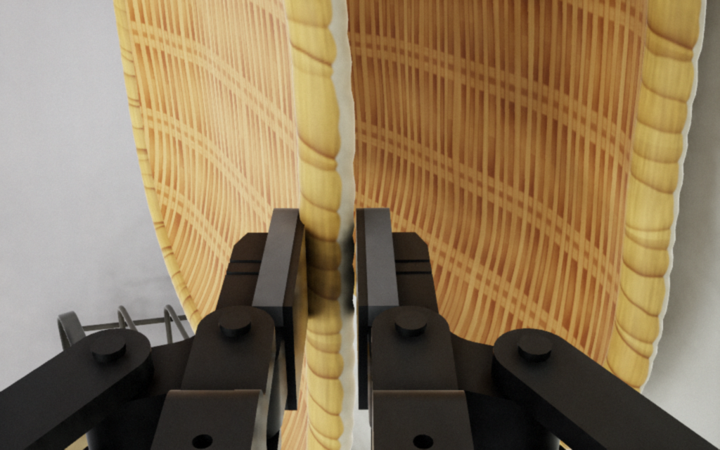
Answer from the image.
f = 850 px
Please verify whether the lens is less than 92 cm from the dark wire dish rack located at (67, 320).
Yes.
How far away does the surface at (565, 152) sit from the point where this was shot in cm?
22.9 cm.
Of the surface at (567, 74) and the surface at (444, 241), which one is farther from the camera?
The surface at (444, 241).
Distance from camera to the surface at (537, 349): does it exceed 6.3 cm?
Yes.
